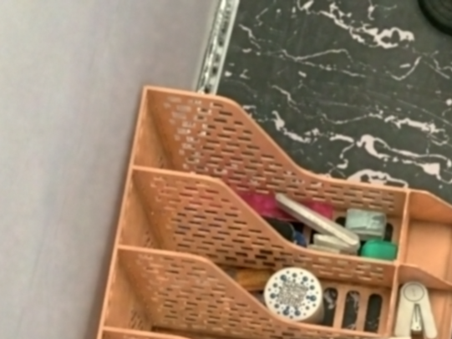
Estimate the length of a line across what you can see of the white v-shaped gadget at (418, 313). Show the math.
Real size ≈ 5.3 cm
Opposite edges: (415, 333), (423, 284)
Apparent size = √((423 − 415)² + (333 − 284)²) = 50 px
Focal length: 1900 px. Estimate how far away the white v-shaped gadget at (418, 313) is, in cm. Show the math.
Distance from the camera = focal length × real size / apparent size = 1900 × 5.3 / 50 = 201.4 cm
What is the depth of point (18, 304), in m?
1.519
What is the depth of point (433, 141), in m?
2.099
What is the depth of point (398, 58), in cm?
212.1
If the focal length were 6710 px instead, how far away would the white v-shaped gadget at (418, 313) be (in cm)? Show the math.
Distance from the camera = focal length × real size / apparent size = 6710 × 5.3 / 50 = 711.3 cm
